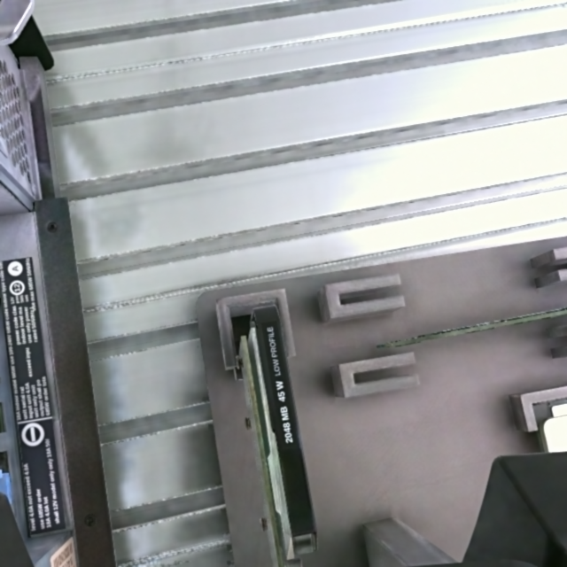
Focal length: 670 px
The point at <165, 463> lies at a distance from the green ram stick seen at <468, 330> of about 154 mm.
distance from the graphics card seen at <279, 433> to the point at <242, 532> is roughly 93 mm
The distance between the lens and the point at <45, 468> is 294 mm.
